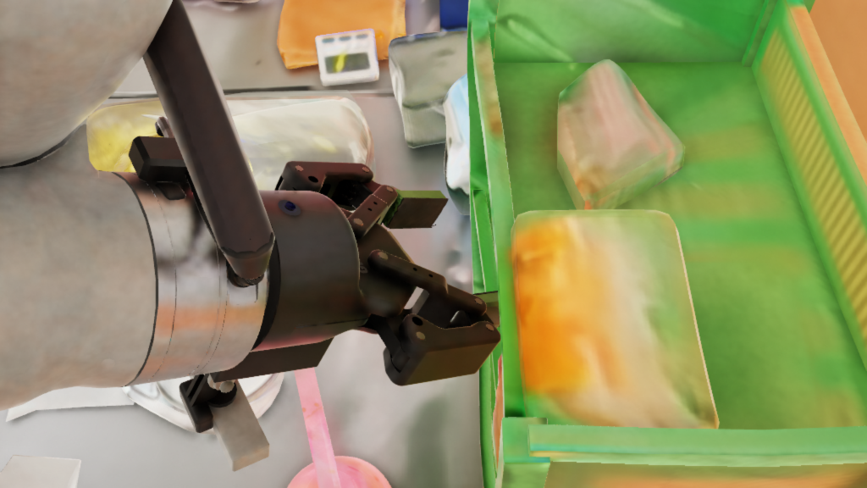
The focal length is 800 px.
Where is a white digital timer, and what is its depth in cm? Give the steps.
Pixel: (353, 66)
Edge pixels: (317, 61), (376, 54)
Apparent size = √((376 - 317)² + (61 - 54)²) = 59 px
Actual size ≈ 7.0 cm
Depth = focal length × actual size / apparent size = 800 × 7.0 / 59 = 94.9 cm
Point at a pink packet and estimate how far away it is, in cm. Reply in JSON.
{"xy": [594, 169], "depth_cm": 41.6}
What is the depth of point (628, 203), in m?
0.422
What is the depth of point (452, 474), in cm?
66.4
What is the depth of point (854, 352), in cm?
36.5
